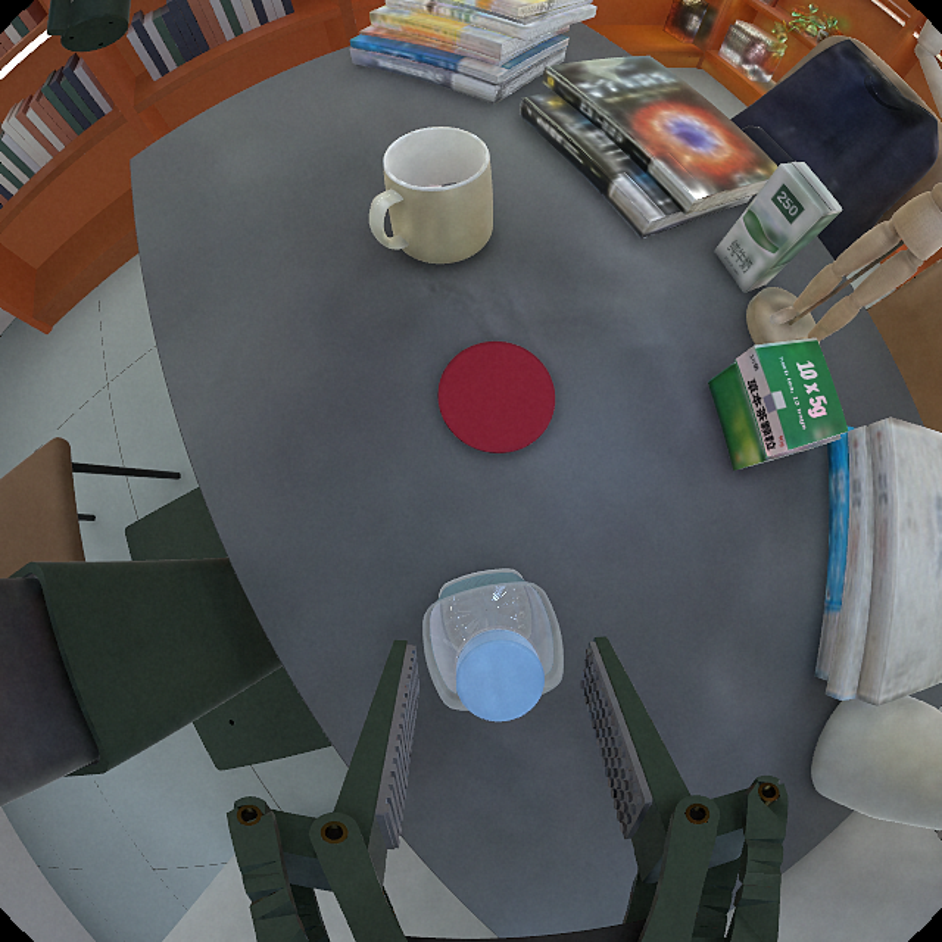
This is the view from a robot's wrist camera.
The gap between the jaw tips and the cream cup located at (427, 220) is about 29.4 cm.
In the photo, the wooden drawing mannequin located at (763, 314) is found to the right of the gripper.
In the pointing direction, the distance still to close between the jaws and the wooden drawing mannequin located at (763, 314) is 22.8 cm.
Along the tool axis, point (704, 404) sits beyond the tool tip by 20.9 cm.
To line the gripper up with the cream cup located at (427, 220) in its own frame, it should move 4.3 cm left and 20.4 cm up.
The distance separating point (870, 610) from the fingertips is 33.5 cm.
